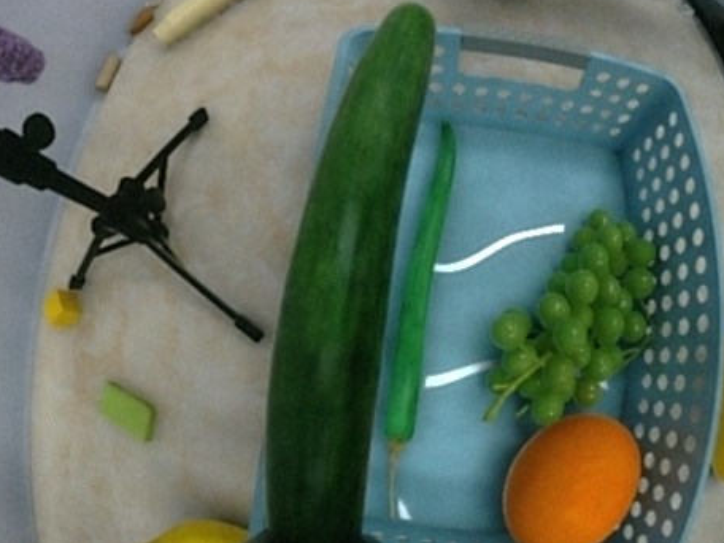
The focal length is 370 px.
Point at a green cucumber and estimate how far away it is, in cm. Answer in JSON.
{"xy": [394, 65], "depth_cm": 10.4}
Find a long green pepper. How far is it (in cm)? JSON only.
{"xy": [412, 367], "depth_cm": 19.3}
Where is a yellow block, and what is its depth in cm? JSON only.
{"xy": [62, 307], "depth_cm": 26.0}
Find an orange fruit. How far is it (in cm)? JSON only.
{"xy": [548, 478], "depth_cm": 13.1}
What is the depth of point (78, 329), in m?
0.282
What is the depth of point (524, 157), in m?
0.221
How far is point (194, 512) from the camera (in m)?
0.223
